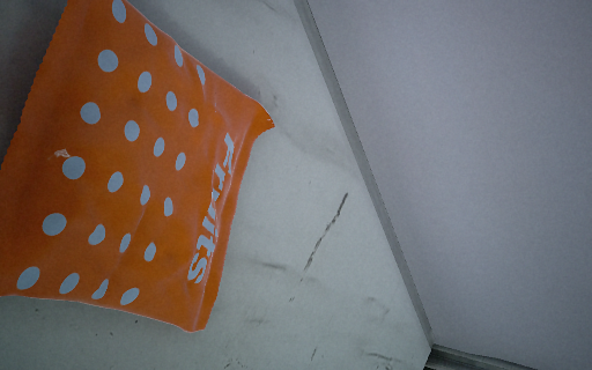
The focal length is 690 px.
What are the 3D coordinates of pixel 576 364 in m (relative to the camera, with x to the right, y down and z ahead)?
(0.263, 0.169, 0.644)

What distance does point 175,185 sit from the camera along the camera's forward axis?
31.3 cm

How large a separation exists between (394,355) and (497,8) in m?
0.35

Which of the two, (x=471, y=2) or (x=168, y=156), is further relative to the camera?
(x=471, y=2)

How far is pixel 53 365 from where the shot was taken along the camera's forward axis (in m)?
0.30

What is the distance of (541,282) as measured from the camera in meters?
0.56

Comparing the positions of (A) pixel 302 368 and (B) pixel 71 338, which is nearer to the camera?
(B) pixel 71 338

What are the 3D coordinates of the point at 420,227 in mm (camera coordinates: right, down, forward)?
(106, 36, 588)

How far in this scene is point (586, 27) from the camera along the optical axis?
1.185ft

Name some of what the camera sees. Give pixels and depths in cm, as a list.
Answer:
- orange snack bag [89, 143]: 26.0 cm

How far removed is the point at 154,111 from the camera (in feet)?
0.95

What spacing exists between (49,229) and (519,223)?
0.36 meters

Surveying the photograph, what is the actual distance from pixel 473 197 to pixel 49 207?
338 millimetres

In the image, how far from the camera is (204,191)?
0.33 meters

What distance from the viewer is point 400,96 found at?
0.47 metres

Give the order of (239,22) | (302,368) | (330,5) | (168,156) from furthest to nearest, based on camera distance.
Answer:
(302,368) > (330,5) > (239,22) > (168,156)

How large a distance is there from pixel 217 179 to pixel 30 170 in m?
0.11

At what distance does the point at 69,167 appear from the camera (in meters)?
0.26
